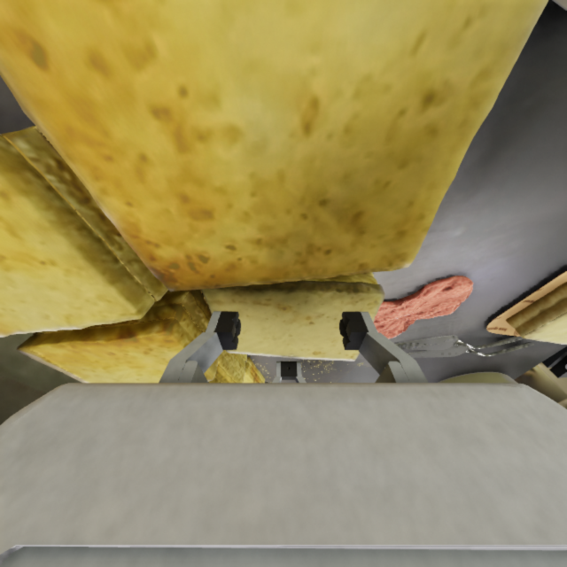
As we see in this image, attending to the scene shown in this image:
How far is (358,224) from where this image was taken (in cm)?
9.1

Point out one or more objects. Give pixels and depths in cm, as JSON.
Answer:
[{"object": "salmon-red cloth", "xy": [448, 294], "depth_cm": 28.2}, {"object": "silver cake server", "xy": [456, 353], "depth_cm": 42.1}, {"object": "light brown cake board", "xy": [497, 326], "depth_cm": 35.2}]

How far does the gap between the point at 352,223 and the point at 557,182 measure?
0.278 meters

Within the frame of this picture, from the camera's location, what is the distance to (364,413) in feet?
0.219

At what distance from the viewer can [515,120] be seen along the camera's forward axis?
0.163m

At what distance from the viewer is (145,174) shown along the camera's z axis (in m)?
0.070

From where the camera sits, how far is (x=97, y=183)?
0.072m

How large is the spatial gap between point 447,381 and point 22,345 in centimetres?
77.8

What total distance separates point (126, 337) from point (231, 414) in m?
0.147

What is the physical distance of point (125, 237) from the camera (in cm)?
8.7

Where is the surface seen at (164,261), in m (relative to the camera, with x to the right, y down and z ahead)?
(-0.060, -0.011, 0.097)

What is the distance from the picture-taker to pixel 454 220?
0.728 feet

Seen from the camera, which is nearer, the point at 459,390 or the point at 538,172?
the point at 459,390

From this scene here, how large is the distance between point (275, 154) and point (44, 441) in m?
0.119

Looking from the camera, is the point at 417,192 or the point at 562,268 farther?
the point at 562,268

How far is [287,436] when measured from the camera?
6.2 centimetres

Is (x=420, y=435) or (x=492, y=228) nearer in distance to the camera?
(x=420, y=435)

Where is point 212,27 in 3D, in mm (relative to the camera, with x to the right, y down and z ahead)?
(-18, -63, 47)
